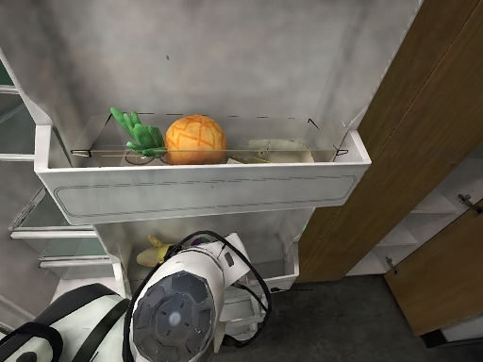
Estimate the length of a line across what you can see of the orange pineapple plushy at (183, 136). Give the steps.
Real size ~ 13.0 cm
Endpoints: (127, 131), (226, 140)
Size in pixels = sqrt((226 - 127)**2 + (140 - 131)**2) = 99 px
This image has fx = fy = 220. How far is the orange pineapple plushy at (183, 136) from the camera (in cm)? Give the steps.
Depth = focal length * real size / size in pixels = 220 * 13.0 / 99 = 28.9 cm
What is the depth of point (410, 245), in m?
1.28
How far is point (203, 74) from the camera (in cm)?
33.8
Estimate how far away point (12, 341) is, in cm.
16.1
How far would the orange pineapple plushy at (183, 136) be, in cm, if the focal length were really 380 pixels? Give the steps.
Depth = focal length * real size / size in pixels = 380 * 13.0 / 99 = 49.9 cm
